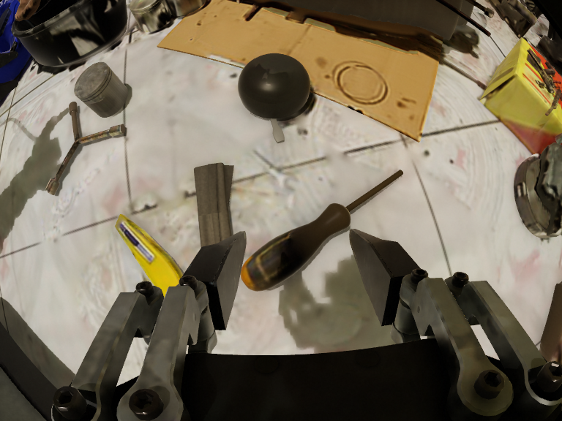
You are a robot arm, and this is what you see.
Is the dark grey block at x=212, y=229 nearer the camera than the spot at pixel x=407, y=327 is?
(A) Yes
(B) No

B

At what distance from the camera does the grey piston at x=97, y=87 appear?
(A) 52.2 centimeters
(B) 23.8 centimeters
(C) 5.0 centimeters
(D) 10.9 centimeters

B

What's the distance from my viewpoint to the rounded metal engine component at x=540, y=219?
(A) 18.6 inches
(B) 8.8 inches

B

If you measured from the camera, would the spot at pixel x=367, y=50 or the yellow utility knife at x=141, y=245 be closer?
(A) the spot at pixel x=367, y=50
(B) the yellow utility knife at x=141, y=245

B

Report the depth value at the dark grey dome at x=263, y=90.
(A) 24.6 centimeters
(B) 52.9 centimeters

A

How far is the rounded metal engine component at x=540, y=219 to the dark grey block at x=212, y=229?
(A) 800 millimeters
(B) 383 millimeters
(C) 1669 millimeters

B

